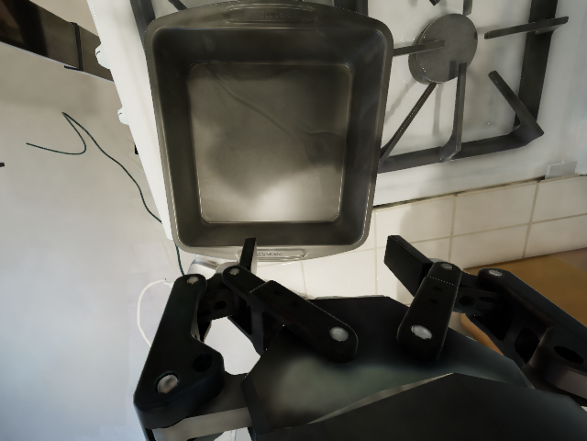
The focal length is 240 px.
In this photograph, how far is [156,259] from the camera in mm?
1312

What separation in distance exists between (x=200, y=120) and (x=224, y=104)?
3.2cm

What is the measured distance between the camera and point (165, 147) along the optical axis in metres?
0.220

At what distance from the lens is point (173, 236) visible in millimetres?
248

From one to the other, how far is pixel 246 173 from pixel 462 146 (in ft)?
0.940

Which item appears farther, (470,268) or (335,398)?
(470,268)

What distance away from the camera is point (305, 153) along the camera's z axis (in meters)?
0.284

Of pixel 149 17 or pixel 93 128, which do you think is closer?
pixel 149 17

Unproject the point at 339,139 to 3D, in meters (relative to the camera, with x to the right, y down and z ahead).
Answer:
(0.051, -0.095, 0.284)

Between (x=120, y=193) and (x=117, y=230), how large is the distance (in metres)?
0.216

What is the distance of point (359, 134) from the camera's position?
10.37 inches

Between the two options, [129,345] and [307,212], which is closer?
[307,212]

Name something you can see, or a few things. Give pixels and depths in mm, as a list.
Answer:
- dark grey baking tray [282, 133]: 273 mm
- grate [541, 19]: 297 mm

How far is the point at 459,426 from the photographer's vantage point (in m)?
0.038

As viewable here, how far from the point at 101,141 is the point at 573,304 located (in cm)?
155.6

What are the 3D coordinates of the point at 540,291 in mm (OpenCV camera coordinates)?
(306, 89, 329)

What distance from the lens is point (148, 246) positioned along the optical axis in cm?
128.1

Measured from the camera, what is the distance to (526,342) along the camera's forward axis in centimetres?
10.2
